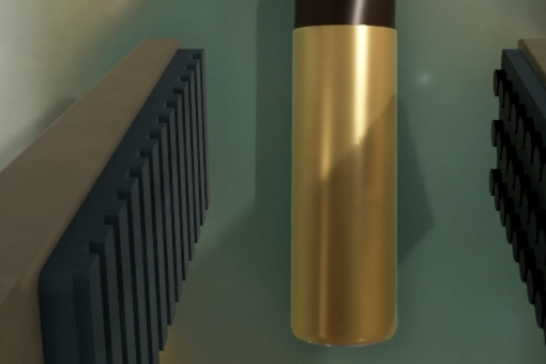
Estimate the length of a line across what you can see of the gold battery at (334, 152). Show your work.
True span ≈ 1.4 cm
Endpoints: (292, 152), (397, 152)
Apparent span = 397 - 292 = 105 px
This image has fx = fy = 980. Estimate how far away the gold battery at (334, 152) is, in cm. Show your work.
Depth = focal length · true span / apparent span = 980 · 1.4 / 105 = 13.1 cm
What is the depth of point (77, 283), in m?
0.061
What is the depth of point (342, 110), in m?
0.124
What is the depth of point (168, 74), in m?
0.101
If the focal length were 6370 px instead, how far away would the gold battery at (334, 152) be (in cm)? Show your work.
Depth = focal length · true span / apparent span = 6370 · 1.4 / 105 = 84.9 cm
